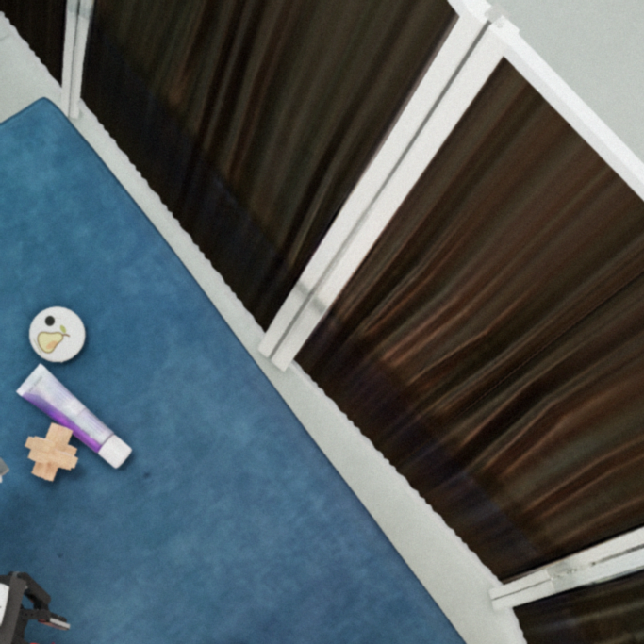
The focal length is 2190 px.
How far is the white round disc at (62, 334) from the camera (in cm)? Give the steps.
Real size ≈ 7.1 cm
Opposite edges: (29, 334), (84, 334)
Size in the image = 84 - 29 = 55 px
Depth = focal length × real size / size in the image = 2190 × 7.1 / 55 = 282.7 cm
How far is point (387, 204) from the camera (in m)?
2.57
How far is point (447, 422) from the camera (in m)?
3.12
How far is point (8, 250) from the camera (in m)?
2.89
